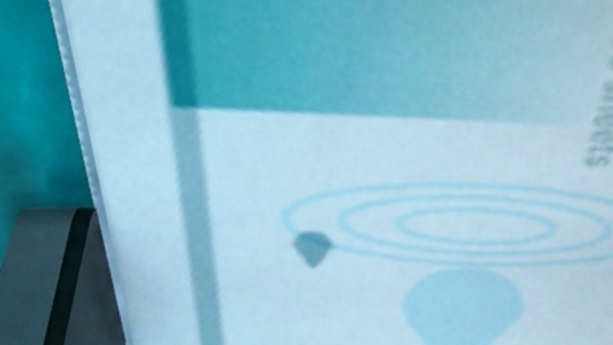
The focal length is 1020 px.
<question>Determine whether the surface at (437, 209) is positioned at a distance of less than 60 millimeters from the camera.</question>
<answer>No</answer>
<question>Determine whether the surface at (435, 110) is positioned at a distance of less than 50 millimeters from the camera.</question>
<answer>No</answer>
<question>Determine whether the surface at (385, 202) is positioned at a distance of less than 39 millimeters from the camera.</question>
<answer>No</answer>
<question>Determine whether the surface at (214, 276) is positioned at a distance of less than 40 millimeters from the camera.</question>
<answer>No</answer>
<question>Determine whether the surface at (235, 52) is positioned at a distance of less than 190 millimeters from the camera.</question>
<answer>Yes</answer>
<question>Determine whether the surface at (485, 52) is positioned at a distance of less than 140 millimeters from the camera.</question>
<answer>Yes</answer>
